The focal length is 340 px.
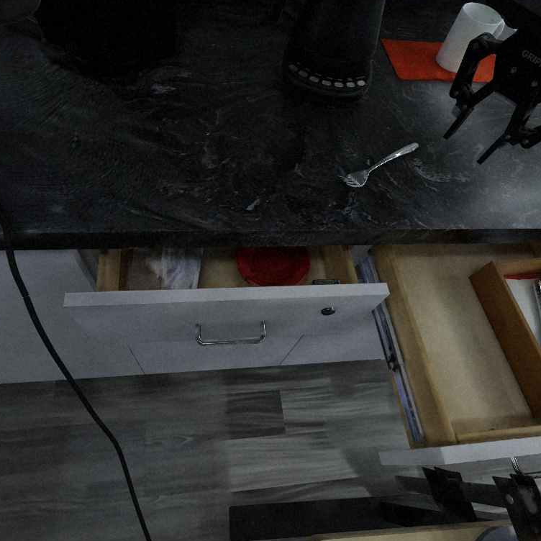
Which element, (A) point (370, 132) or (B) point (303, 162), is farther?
(A) point (370, 132)

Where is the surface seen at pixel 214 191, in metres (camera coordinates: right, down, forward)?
(-0.082, -0.106, 0.482)

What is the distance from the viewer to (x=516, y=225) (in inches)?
21.91

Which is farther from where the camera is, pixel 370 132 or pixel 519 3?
pixel 370 132

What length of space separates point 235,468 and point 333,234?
904mm

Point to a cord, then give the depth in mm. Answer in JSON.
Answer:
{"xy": [45, 341], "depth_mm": 419}

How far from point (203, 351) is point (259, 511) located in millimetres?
501

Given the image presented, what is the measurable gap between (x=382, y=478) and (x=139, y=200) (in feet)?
3.835

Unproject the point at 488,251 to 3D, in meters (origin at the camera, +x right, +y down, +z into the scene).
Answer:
(0.426, -0.029, 0.730)

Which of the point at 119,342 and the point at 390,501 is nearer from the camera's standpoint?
the point at 119,342

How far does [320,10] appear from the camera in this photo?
0.566 metres

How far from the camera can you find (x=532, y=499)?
0.958 ft

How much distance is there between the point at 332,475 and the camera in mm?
1089

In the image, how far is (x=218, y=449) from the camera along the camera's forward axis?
1058mm

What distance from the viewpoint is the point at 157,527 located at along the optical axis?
0.914m

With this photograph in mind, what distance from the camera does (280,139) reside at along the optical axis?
1.842 ft

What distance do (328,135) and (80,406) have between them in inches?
42.62

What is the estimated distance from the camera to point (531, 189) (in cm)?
60.7
